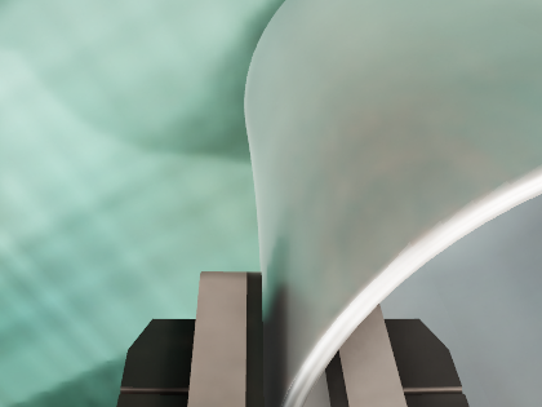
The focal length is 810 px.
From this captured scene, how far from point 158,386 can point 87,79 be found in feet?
0.346

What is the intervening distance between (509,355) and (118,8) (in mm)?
98

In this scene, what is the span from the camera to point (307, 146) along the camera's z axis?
99 mm

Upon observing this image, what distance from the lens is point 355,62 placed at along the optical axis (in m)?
0.105

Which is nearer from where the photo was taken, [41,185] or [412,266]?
[412,266]

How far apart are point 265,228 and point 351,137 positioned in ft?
0.073

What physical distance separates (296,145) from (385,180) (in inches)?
1.14

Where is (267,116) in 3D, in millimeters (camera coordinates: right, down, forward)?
(-1, -13, 125)

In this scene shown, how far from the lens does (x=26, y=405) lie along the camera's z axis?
0.720ft

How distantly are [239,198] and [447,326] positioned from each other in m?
0.062

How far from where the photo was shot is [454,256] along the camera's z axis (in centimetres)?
16.1

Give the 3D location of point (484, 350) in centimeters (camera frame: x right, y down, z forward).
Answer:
(3.6, 2.5, 14.0)

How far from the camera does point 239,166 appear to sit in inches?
7.24

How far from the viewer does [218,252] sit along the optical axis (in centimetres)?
19.7

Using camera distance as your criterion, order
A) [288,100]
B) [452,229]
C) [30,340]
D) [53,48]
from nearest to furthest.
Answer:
1. [452,229]
2. [288,100]
3. [53,48]
4. [30,340]

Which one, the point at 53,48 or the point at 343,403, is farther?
the point at 53,48

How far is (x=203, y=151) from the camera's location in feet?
0.595

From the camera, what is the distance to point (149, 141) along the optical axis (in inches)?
7.04

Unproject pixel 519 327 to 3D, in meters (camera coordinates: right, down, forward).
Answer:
(0.043, 0.021, 0.142)

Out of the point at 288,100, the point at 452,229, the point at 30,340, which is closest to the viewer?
the point at 452,229

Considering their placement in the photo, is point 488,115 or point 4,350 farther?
point 4,350

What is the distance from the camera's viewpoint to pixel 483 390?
13.4cm

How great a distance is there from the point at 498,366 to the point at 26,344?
4.86 inches
